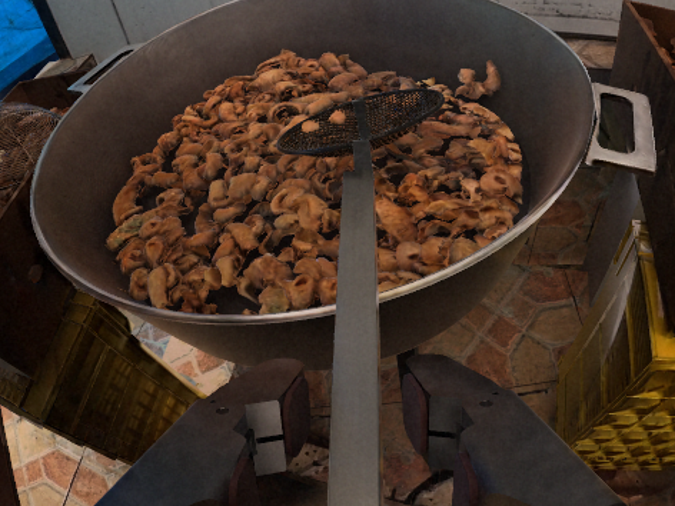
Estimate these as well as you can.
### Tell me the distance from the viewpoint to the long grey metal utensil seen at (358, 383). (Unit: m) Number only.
0.201

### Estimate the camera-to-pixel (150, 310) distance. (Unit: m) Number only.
0.283

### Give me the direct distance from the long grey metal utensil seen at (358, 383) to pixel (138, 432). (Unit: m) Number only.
0.665

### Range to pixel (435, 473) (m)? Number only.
0.756

